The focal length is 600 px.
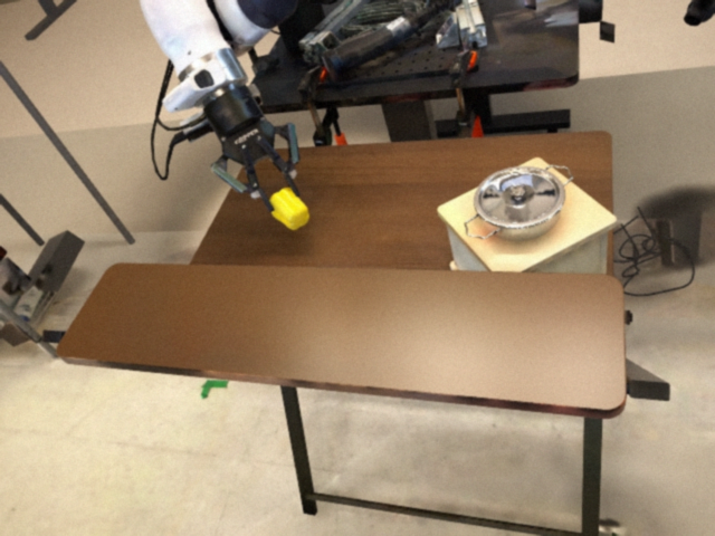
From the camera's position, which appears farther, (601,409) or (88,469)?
(88,469)

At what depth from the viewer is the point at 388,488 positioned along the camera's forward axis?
1.38 metres

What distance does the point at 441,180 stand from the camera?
94.1 cm

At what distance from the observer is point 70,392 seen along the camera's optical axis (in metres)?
1.84

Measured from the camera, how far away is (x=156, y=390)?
69.05 inches

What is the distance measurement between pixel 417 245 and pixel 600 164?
29.3cm

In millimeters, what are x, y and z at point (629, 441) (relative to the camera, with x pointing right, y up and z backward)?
(592, -378, -1307)

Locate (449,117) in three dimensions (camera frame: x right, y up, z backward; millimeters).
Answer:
(350, 571, -2283)

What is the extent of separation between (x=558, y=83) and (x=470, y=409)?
0.82 m

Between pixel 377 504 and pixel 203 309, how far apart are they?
784mm

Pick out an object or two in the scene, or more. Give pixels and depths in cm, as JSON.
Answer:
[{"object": "yellow bell pepper", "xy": [292, 208], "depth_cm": 87.6}, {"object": "silver pot lid", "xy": [535, 202], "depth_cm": 65.8}]

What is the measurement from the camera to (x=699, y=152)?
5.993 feet

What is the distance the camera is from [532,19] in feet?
3.48

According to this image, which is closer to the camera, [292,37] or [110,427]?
[292,37]

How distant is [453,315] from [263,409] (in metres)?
1.12

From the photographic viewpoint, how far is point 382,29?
1046 mm

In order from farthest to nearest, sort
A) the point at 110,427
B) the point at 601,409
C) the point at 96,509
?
the point at 110,427 → the point at 96,509 → the point at 601,409

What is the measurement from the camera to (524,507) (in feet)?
4.17
